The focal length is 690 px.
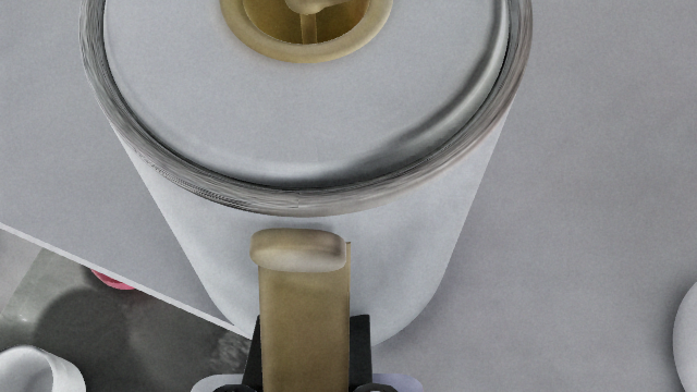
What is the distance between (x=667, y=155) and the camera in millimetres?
262

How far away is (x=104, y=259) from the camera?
0.254 meters

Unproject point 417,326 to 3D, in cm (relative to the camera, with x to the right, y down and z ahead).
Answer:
(2.4, 4.5, 24.0)

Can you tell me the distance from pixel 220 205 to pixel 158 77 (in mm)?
27

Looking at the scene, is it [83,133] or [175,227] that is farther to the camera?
[83,133]

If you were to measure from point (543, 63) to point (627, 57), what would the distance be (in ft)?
0.112

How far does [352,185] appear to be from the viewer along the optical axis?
0.410 feet

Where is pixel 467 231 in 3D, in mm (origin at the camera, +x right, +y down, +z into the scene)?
(44, 13, 253)

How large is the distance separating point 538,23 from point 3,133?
223 mm

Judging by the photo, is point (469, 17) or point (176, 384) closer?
point (469, 17)

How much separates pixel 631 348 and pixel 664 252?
0.038 meters

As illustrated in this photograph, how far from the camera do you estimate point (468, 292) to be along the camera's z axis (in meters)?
0.244

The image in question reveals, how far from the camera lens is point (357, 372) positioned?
16.4 centimetres

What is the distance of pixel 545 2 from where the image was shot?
292mm

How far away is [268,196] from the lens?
0.121 meters

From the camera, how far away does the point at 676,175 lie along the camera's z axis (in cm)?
25.8

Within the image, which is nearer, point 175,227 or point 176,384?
point 175,227
